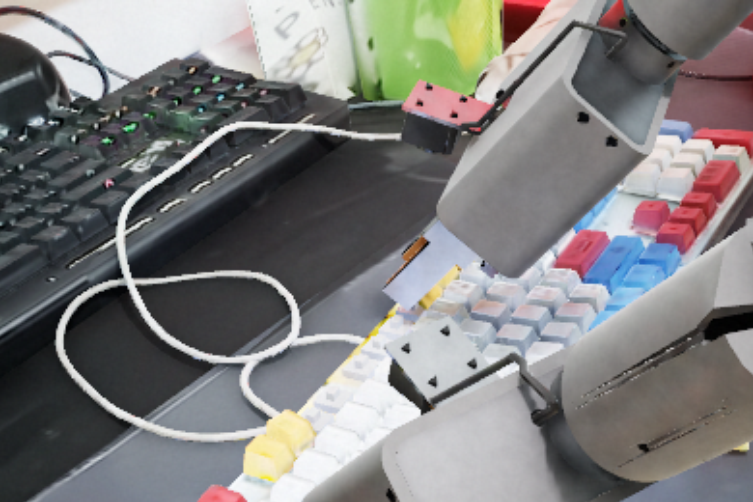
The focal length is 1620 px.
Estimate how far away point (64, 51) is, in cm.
106.7
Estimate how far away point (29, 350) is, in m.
0.82
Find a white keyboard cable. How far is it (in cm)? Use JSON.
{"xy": [122, 261], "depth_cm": 84.7}
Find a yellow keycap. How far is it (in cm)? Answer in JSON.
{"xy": [263, 460], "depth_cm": 65.9}
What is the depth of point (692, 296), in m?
0.38
